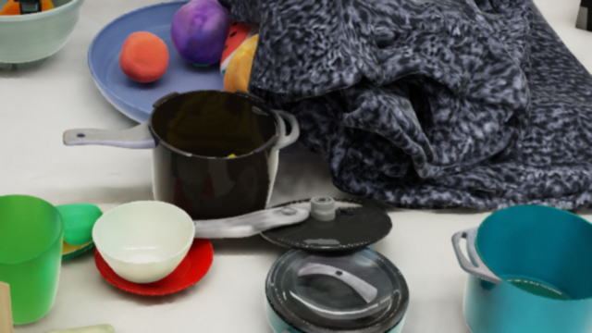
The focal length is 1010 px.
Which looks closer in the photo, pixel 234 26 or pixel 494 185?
pixel 494 185

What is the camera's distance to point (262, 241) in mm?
887

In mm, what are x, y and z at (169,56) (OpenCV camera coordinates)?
(-139, -121, 1115)

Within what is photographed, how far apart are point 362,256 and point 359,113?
119 millimetres

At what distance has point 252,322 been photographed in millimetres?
807

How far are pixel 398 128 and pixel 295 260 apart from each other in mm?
142

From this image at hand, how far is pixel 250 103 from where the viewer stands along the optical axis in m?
0.923

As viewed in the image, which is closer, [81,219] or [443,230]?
[81,219]

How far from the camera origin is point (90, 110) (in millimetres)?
1029

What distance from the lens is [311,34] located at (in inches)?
35.09

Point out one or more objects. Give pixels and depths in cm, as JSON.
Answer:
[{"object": "black pot lid", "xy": [302, 226], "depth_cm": 85.7}, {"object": "purple toy fruit", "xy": [190, 40], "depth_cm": 105.8}, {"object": "black toy pot", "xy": [189, 175], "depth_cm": 85.2}, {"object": "red toy strawberry", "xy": [144, 67], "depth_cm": 103.7}, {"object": "small cream bowl", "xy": [129, 247], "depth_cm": 85.4}]

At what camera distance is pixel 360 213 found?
889 mm

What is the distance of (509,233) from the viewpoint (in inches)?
33.09

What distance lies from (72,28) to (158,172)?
0.269 m

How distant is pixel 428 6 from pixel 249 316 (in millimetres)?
342

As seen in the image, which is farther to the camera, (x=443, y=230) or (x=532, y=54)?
(x=532, y=54)

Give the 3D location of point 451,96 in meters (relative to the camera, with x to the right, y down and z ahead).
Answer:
(0.143, -0.064, 0.929)

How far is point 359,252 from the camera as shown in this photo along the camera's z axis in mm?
833
